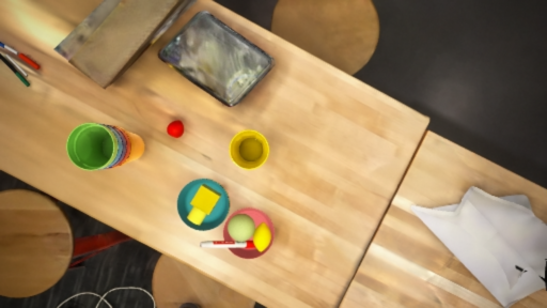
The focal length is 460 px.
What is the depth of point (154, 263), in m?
2.123
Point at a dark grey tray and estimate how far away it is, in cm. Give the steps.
Pixel: (237, 63)
Endpoints: (180, 32), (255, 85)
Apparent span = sqrt((255 - 180)^2 + (85 - 32)^2) = 92 px
Real span ≈ 21.2 cm
Depth = focal length * real span / apparent span = 460 * 21.2 / 92 = 106.0 cm
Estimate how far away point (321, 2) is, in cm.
144.0
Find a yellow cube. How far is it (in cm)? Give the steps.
Pixel: (212, 198)
Endpoints: (199, 209), (212, 188)
Apparent span = sqrt((212 - 199)^2 + (209 - 188)^2) = 25 px
Real span ≈ 5.7 cm
Depth = focal length * real span / apparent span = 460 * 5.7 / 25 = 104.9 cm
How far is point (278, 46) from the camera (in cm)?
112.4
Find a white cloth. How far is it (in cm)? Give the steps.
Pixel: (496, 227)
Endpoints: (461, 262), (528, 199)
Apparent span = sqrt((528 - 461)^2 + (262 - 199)^2) = 92 px
Real span ≈ 22.6 cm
Depth = focal length * real span / apparent span = 460 * 22.6 / 92 = 113.0 cm
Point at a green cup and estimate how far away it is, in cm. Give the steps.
Pixel: (90, 145)
Endpoints: (66, 147), (118, 147)
Apparent span = 118 - 66 = 52 px
Real span ≈ 9.7 cm
Depth = focal length * real span / apparent span = 460 * 9.7 / 52 = 85.8 cm
